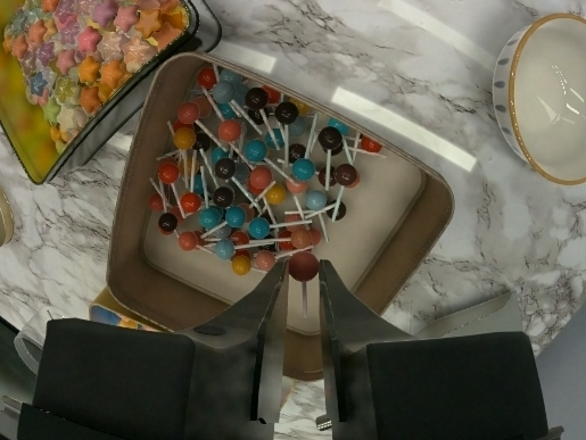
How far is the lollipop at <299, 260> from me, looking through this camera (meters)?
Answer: Around 0.14 m
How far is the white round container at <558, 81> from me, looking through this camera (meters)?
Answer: Around 0.17 m
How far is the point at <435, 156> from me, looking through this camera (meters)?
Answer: Around 0.21 m
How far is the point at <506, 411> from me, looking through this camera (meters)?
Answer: Around 0.02 m
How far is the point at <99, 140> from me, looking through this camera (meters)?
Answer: Around 0.21 m
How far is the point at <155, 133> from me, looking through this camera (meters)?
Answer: Around 0.19 m
